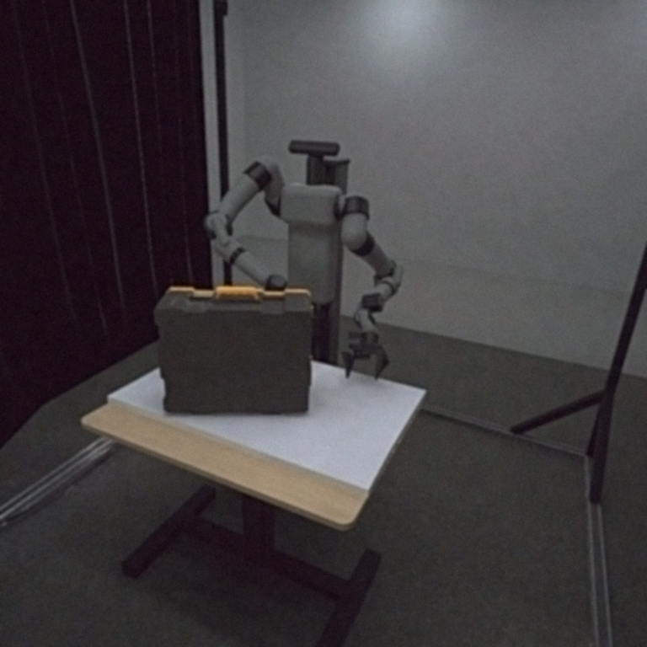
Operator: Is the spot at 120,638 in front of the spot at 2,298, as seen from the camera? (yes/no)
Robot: yes
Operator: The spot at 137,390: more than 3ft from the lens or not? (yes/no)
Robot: yes
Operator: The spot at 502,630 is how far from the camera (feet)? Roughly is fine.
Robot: 5
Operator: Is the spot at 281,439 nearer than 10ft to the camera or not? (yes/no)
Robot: yes
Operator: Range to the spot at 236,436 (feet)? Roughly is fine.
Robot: 4
